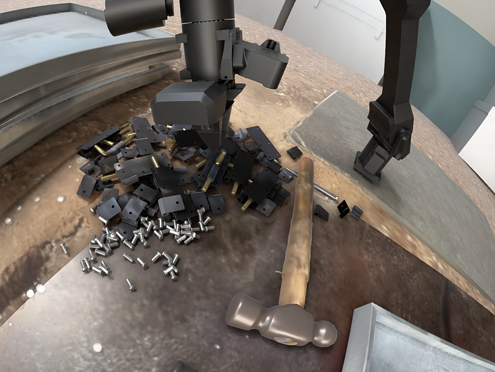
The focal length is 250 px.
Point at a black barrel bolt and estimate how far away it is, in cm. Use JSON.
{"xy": [245, 163], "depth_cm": 38.0}
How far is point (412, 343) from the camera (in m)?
0.248
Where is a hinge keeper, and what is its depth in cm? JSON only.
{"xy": [198, 199], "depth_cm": 30.4}
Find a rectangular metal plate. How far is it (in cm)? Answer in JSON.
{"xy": [257, 136], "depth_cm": 43.3}
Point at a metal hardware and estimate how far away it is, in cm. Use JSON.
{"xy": [220, 157], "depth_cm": 33.6}
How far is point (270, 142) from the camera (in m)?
0.435
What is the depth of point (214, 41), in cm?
22.0
